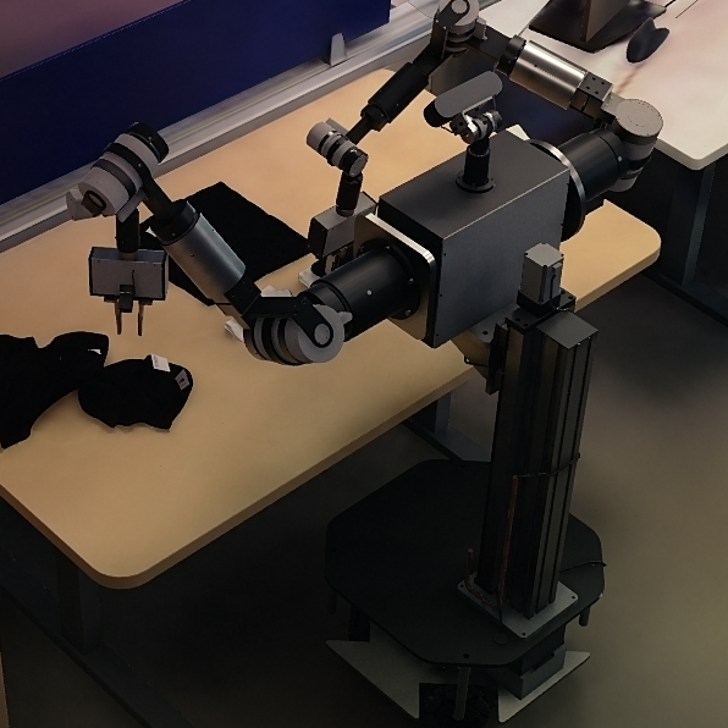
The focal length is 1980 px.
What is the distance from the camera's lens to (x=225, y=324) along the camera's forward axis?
395.3 centimetres

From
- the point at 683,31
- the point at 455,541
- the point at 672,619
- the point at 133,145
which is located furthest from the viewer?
the point at 683,31

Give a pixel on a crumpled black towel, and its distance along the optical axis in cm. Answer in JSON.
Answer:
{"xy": [142, 382], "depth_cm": 379.4}

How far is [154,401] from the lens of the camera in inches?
148.50

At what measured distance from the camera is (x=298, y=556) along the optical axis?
14.832 feet

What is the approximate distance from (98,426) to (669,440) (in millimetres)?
1690

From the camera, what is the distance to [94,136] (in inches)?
164.85

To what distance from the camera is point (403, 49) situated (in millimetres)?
4735

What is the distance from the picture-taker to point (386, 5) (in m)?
4.659

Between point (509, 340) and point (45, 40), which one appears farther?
point (45, 40)

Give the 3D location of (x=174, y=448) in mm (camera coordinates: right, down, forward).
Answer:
(-355, 159, 3702)

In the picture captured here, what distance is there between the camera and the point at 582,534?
416.8 centimetres

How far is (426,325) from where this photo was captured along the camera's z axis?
11.450 ft

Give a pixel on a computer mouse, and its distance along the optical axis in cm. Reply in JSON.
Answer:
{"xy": [646, 36], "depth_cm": 472.0}

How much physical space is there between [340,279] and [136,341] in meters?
0.676

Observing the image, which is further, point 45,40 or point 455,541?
point 45,40

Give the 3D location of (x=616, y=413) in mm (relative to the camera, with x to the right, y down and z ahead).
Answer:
(629, 123, 4934)

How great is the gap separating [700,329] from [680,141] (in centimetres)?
86.7

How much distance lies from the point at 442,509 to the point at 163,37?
3.808 feet
